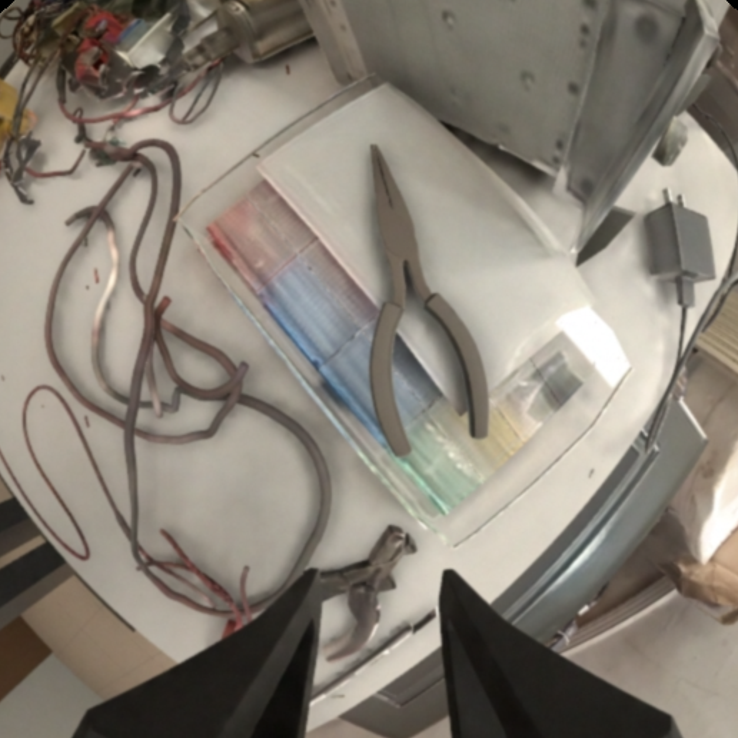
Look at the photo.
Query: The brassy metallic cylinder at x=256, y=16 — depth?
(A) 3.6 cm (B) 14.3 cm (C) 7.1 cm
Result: B
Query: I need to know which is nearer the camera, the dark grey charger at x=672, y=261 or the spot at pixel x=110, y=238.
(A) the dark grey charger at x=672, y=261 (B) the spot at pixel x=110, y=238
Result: A
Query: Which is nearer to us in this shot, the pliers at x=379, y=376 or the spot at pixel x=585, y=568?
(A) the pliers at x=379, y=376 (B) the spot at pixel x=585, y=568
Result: A
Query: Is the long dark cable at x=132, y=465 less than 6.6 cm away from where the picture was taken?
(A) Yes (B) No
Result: B
